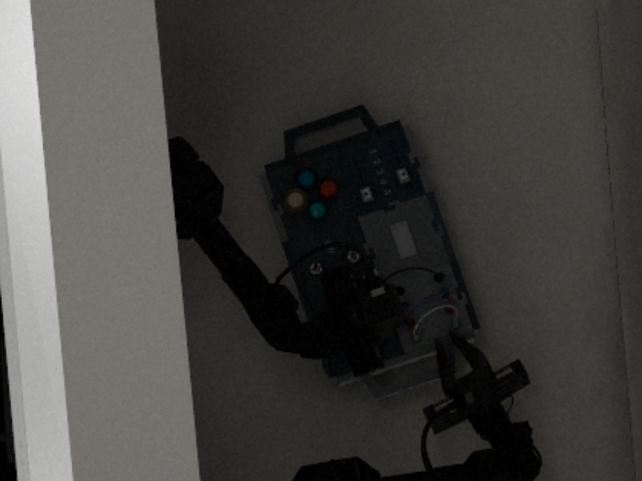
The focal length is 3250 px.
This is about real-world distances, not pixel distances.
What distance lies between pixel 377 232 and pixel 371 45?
290 millimetres

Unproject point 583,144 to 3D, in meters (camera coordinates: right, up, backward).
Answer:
(0.369, 0.135, -4.595)

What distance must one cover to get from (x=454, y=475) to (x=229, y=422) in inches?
16.06

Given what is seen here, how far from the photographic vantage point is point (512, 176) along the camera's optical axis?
4592 mm

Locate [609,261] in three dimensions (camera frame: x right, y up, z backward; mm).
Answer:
(404, -29, -4577)

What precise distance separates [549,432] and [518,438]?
189mm

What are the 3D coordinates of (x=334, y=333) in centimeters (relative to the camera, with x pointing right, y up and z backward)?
(1.8, -12.4, -434.5)

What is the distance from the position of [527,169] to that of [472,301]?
202 mm

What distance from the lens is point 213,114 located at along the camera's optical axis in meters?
4.607

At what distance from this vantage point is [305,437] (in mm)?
4556

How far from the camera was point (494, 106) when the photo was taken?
460.3cm

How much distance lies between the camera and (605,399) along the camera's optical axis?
14.949 feet

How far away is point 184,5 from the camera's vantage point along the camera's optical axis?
4624 millimetres

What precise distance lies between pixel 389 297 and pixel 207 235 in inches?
11.30

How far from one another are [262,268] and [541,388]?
42.5 cm

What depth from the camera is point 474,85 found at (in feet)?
15.113

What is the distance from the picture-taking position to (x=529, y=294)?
15.005 feet

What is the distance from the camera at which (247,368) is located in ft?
14.985
